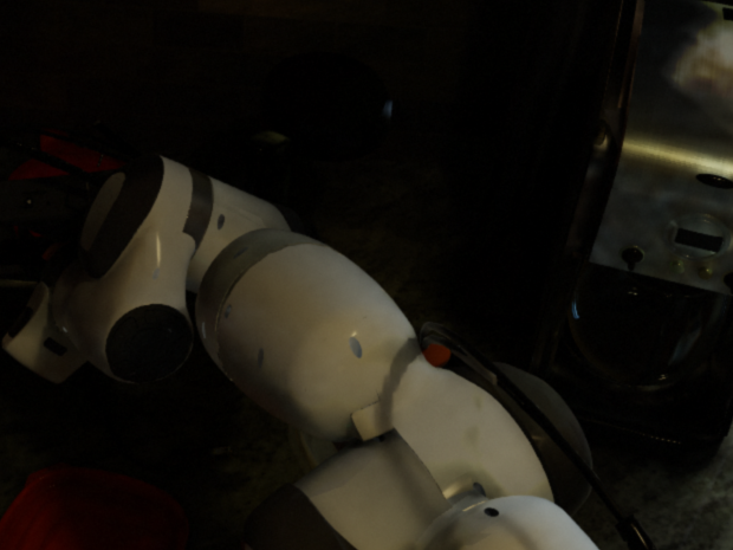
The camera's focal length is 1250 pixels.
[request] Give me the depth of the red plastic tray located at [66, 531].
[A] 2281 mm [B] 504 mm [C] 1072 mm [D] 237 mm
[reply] [C] 1072 mm
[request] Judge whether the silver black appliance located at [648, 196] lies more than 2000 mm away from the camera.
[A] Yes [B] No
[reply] [B] No
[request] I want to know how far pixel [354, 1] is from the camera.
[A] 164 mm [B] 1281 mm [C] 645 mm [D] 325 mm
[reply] [B] 1281 mm
